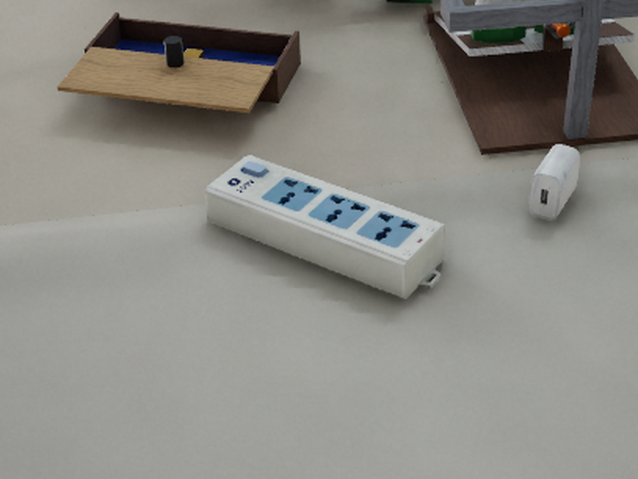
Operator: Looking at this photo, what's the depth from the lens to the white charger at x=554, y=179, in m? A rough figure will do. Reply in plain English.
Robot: Depth: 0.89 m.
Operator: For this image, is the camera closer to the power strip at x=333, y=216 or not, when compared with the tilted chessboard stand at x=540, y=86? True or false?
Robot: true
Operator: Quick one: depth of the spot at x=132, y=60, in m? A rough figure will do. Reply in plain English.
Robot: It's roughly 1.06 m from the lens.
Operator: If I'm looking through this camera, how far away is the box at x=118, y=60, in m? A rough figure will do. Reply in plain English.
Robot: Roughly 1.06 m.
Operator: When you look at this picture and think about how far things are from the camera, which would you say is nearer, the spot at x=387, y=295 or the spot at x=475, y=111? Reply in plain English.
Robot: It looks like the spot at x=387, y=295 is nearer.
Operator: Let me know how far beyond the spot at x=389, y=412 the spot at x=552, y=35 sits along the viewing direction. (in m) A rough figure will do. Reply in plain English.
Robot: My estimate is 0.27 m.
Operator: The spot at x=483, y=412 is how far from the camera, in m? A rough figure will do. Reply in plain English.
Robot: Close to 0.75 m.
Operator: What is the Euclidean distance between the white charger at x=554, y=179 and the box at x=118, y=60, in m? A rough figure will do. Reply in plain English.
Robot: Somewhere around 0.40 m.
